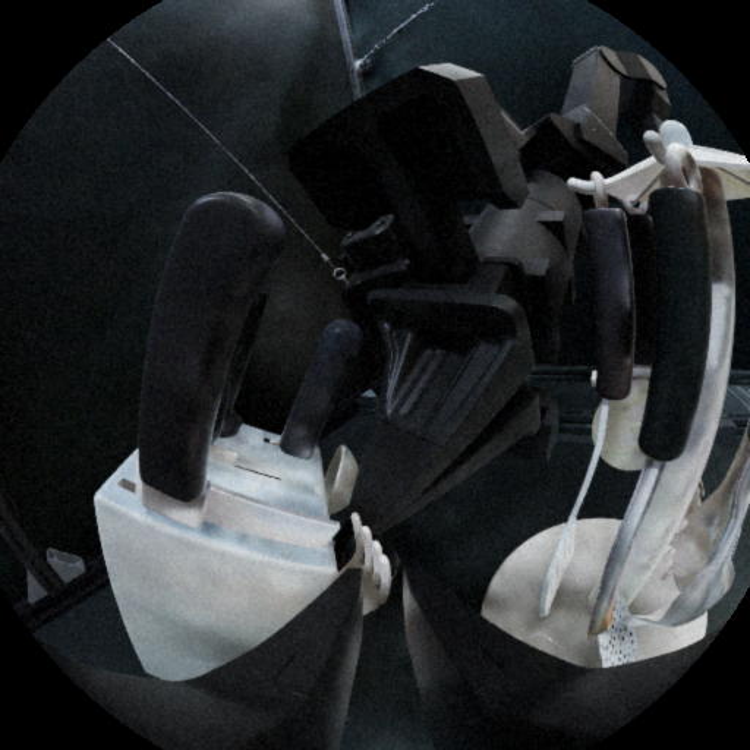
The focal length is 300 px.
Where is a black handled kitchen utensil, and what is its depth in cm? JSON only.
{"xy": [671, 330], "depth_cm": 3.6}
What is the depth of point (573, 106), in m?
0.127
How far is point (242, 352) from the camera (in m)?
0.095
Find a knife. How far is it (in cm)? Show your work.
Location: (306, 432)
Edge pixels: (303, 380), (336, 396)
Size in the image = √((336 − 303)² + (396 − 380)²) = 37 px
Physical size ≈ 1.3 cm
Distance = focal length × physical size / size in the image = 300 × 1.3 / 37 = 10.5 cm
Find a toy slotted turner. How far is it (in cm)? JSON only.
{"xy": [602, 251], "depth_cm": 6.0}
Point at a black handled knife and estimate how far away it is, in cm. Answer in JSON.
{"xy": [173, 428], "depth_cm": 4.1}
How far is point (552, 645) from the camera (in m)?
0.077
